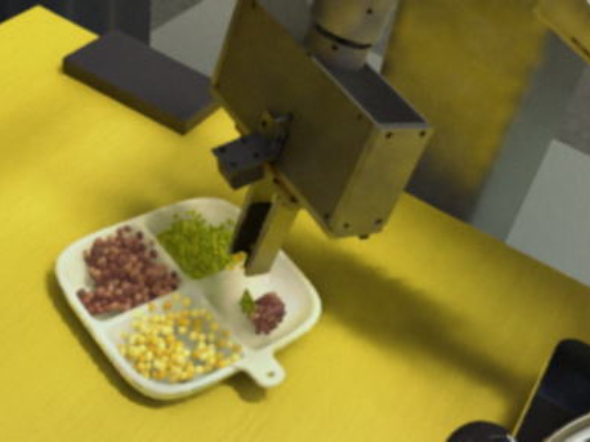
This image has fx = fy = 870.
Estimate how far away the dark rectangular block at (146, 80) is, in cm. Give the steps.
True span ≈ 14.8 cm
Endpoints: (81, 46), (211, 115)
Apparent span = √((211 − 81)² + (115 − 46)²) = 147 px
Depth = focal length × true span / apparent span = 870 × 14.8 / 147 = 87.6 cm
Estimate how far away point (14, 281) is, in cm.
65.7
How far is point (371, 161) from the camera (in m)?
0.503
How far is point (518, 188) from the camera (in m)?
0.931
